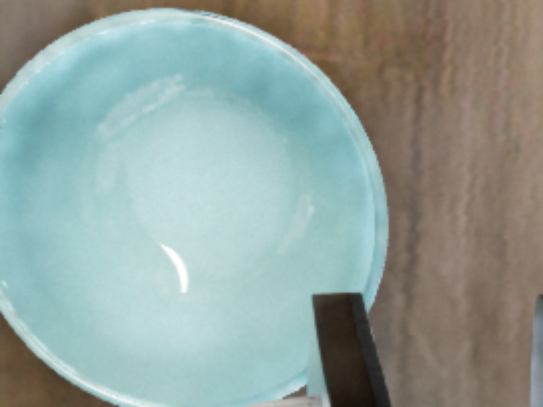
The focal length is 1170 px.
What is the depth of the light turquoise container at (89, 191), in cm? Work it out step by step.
Actual size ~ 7.5 cm
Edges: (20, 337), (177, 8)
Size in the image = sqrt((177 - 20)**2 + (337 - 8)**2) = 365 px
Depth = focal length * actual size / size in the image = 1170 * 7.5 / 365 = 24.0 cm
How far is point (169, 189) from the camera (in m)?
0.261
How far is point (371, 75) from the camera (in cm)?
26.3
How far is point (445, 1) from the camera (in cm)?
26.0
